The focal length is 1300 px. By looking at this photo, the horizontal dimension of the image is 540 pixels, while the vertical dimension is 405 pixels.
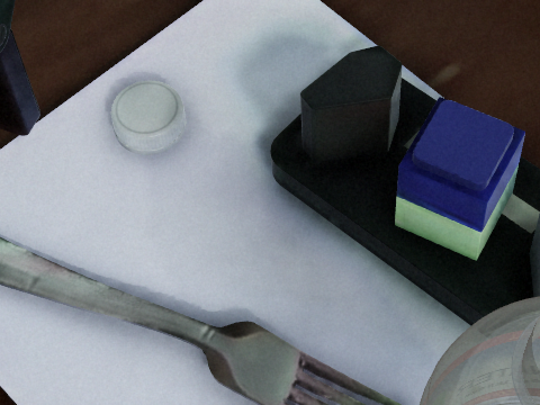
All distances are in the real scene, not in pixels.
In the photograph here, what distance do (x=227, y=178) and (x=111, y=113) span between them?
5.2 centimetres

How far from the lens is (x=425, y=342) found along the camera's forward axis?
17.88 inches

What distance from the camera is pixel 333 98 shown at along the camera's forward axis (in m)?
0.451

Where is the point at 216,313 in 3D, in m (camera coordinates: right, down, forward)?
(-0.019, 0.040, 0.464)

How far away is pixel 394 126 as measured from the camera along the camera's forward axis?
47.8cm

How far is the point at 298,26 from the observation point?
530 millimetres

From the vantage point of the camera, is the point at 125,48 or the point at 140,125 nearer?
the point at 140,125

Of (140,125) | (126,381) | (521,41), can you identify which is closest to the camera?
(126,381)

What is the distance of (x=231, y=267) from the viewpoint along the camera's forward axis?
0.473 metres

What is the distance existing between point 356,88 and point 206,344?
10.3cm

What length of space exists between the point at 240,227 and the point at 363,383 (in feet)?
0.251

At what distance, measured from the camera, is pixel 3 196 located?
1.620ft

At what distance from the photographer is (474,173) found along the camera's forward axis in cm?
42.1

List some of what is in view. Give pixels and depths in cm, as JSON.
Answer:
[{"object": "silver fork", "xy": [261, 375], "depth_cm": 44.5}]

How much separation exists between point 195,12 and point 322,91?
0.105 meters

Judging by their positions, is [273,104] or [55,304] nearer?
[55,304]

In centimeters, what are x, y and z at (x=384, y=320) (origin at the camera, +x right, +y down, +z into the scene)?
(4.0, 4.2, 45.9)

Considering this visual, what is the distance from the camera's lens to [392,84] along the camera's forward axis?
1.485 ft
